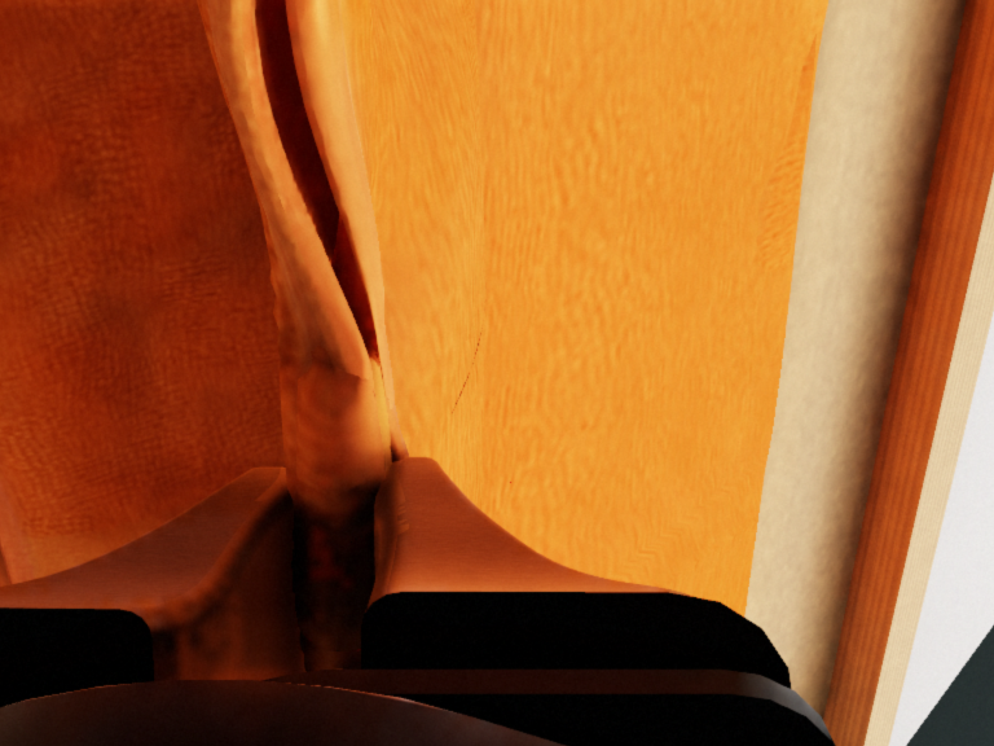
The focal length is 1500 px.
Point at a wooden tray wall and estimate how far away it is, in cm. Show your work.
Location: (879, 643)
Endpoints: (890, 381), (971, 400)
Span in the image = sqrt((971 - 890)^2 + (400 - 381)^2) = 83 px
Actual span ≈ 1.9 cm
Depth = focal length * actual span / span in the image = 1500 * 1.9 / 83 = 34.3 cm
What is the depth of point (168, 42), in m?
0.218
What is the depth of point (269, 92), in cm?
13.5
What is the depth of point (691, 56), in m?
0.234
